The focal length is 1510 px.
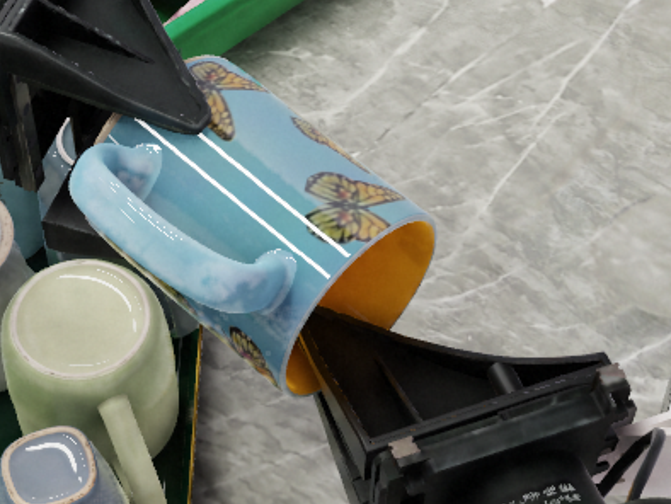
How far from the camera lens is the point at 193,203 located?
541 millimetres

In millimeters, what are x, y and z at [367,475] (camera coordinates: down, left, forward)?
(81, -11, 550)

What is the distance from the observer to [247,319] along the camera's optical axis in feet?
1.755

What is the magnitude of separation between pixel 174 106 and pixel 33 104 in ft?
0.354

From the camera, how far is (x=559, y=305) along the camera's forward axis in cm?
86.4

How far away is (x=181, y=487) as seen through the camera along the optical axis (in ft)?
2.573

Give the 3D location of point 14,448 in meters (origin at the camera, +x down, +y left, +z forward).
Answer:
(0.092, 0.151, 0.700)

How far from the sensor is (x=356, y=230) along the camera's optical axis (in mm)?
526

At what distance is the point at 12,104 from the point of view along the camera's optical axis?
1.912 feet

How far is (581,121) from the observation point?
941 mm

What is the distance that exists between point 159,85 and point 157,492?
259 mm

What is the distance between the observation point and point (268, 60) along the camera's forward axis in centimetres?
96.6

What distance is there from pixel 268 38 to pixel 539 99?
7.01 inches
